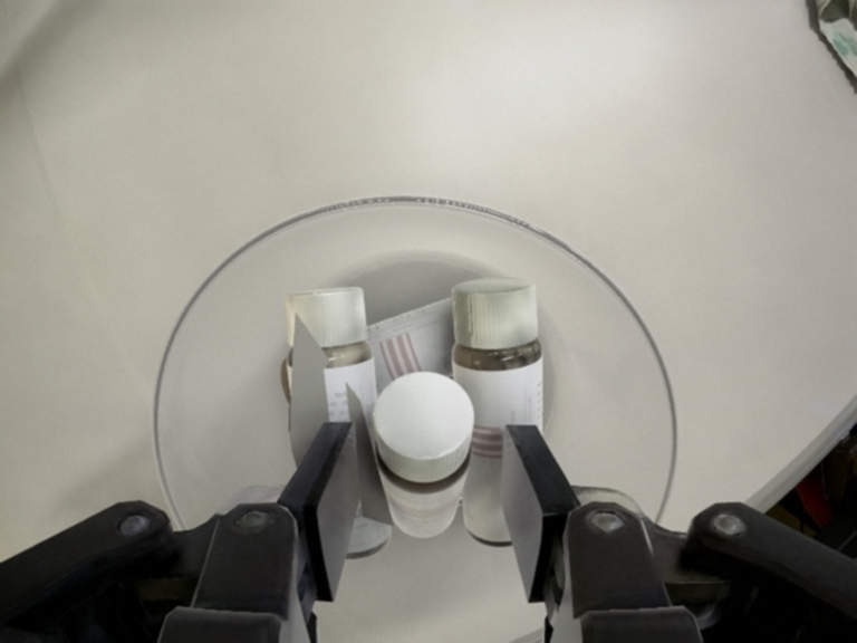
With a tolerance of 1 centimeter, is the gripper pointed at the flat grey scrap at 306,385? No
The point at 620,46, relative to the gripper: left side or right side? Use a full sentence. To reach the point at 620,46, the hand has to go right.
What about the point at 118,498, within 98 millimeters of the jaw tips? No
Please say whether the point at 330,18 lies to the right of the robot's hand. No
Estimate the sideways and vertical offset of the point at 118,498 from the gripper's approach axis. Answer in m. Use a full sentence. Aligning the claw with the point at 118,498 in gripper coordinates takes 0.154 meters left and 0.065 meters down.
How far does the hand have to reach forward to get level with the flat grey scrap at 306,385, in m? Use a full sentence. In the pointing direction, the distance still to close between the jaws and the flat grey scrap at 306,385 is 0.005 meters.
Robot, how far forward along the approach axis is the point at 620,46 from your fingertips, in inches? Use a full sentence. In the pointing direction, the distance still to close between the jaws and the point at 620,46 is 2.4 inches.
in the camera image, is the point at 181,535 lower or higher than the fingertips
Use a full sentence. In the camera image, the point at 181,535 appears lower than the fingertips.
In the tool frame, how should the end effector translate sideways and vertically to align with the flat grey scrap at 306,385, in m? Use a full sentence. In the tool frame, pointing the fingers straight at the flat grey scrap at 306,385 calls for a shift of 0.030 meters left and 0.017 meters up.
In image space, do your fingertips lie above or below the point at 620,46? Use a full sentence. The fingertips appear below the point at 620,46 in the picture.
